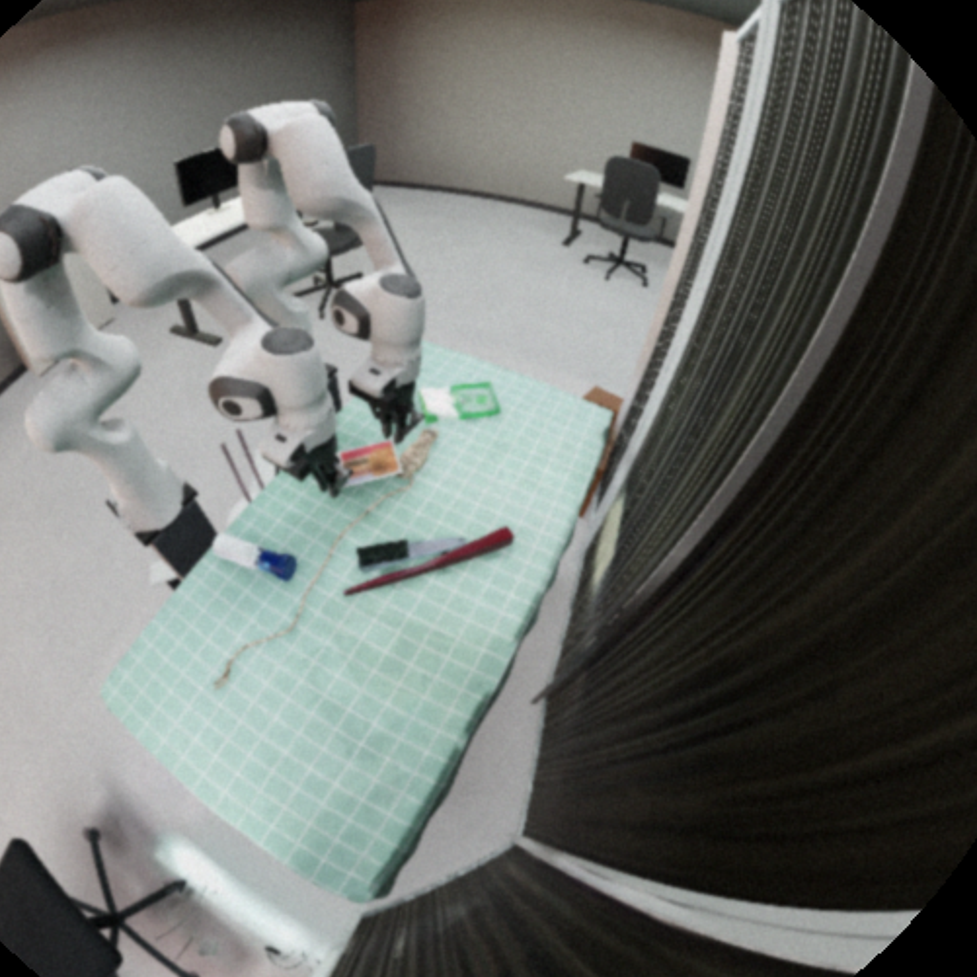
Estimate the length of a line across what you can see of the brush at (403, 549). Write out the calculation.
True size ≈ 17.5 cm
Endpoints: (359, 561), (451, 538)
Size in pixels = √((451 − 359)² + (561 − 538)²) = 95 px
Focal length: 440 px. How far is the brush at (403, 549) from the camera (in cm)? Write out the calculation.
Distance = focal length × true size / size in pixels = 440 × 17.5 / 95 = 81.1 cm
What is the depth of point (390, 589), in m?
0.747
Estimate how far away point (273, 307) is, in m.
0.860
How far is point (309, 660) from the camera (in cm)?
65.8
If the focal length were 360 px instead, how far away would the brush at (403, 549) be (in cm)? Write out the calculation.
Distance = focal length × true size / size in pixels = 360 × 17.5 / 95 = 66.3 cm
